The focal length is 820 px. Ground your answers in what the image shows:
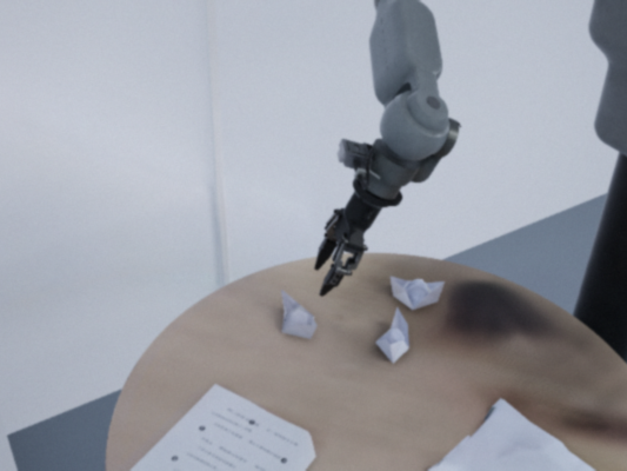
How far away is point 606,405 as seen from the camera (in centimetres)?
127.2

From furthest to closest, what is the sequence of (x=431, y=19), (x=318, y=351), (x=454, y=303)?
(x=454, y=303)
(x=318, y=351)
(x=431, y=19)

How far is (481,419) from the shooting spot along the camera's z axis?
124.4cm

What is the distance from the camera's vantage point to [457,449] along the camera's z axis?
1.198 meters

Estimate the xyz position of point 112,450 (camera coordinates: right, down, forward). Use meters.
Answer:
(-0.288, 0.308, 1.183)

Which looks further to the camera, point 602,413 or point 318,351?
point 318,351

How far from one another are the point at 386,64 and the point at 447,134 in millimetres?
148

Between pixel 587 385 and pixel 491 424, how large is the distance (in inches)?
7.53

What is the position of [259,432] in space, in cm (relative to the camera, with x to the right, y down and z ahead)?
(-8.0, 29.0, 121.3)

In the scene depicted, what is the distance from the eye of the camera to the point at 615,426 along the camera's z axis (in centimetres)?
123.9

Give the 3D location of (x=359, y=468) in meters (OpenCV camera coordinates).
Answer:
(0.065, 0.329, 1.168)

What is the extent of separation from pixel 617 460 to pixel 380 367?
0.375 meters

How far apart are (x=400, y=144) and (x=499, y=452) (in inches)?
18.30

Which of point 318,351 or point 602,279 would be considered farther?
point 602,279

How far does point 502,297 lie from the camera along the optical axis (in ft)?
4.826

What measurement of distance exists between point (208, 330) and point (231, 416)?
19.4 centimetres

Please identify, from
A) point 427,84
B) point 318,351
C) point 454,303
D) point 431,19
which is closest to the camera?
point 427,84

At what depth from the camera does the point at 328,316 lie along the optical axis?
1.421m

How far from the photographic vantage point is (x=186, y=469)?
1.159m

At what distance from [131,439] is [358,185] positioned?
0.496 metres

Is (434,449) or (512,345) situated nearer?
(434,449)

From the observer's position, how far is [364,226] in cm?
124.2

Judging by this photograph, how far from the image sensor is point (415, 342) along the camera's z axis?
137.5 cm
